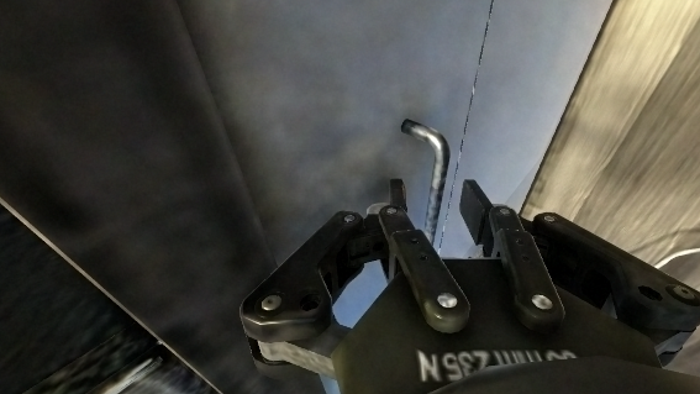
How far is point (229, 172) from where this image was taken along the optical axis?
0.276 feet

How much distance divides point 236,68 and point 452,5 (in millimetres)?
114

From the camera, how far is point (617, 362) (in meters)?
0.032

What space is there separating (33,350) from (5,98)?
0.701 ft

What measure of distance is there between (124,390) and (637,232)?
1.040m

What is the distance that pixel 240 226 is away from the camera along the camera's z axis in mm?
95

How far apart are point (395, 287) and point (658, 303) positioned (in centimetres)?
7.6

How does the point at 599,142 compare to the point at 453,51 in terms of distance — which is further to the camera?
the point at 599,142

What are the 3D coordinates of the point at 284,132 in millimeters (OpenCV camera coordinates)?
(-20, -22, 102)

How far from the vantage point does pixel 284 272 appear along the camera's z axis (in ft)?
0.303

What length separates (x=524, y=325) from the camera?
67mm

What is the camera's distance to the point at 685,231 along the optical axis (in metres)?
0.557

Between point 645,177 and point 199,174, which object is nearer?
point 199,174

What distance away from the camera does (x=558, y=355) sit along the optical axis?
59mm

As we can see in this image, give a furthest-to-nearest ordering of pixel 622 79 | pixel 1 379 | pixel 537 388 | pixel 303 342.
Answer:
pixel 622 79
pixel 1 379
pixel 303 342
pixel 537 388

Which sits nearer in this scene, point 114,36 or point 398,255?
point 114,36

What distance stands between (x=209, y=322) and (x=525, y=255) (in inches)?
4.23

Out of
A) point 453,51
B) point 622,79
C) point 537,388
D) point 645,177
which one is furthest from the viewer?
point 645,177

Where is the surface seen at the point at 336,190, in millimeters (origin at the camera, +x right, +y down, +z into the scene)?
(-3, -3, 134)

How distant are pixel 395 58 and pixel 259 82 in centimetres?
6.4

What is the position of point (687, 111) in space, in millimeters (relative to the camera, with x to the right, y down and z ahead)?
(737, -186, 474)

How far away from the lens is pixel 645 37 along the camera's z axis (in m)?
0.480

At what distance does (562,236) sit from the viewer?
0.323 feet
